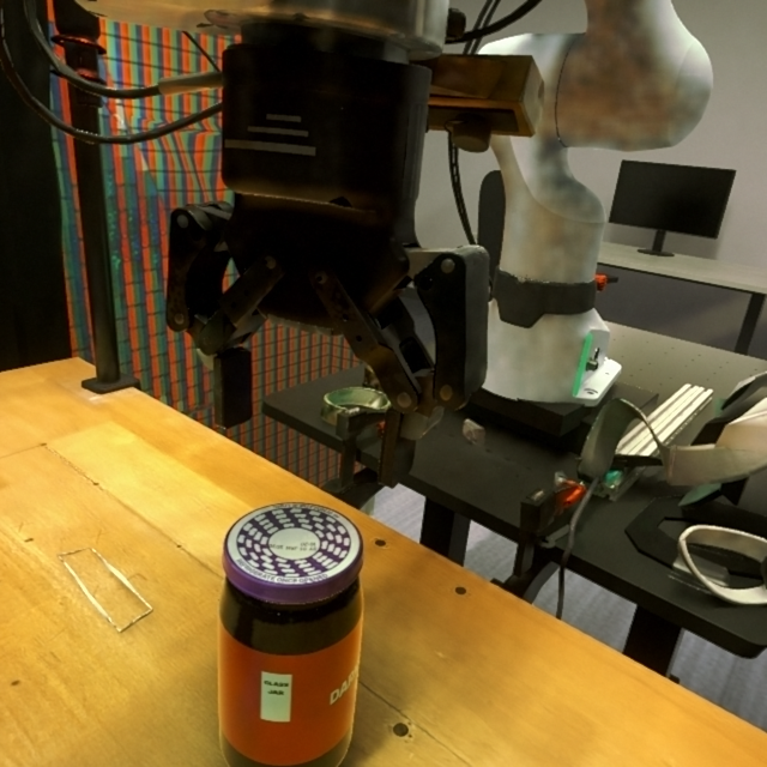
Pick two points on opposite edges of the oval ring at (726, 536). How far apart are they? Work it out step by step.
Real size ≈ 5.6 cm
Edges: (722, 528), (722, 598)
Size in pixels = 598 − 528 = 70 px
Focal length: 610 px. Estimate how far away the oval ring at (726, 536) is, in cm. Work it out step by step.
Distance from the camera = focal length × real size / size in pixels = 610 × 5.6 / 70 = 48.8 cm
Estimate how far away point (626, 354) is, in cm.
116.0
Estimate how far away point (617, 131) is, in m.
0.600
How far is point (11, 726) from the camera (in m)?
0.330
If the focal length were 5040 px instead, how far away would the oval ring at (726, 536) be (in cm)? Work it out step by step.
Distance from the camera = focal length × real size / size in pixels = 5040 × 5.6 / 70 = 403.2 cm
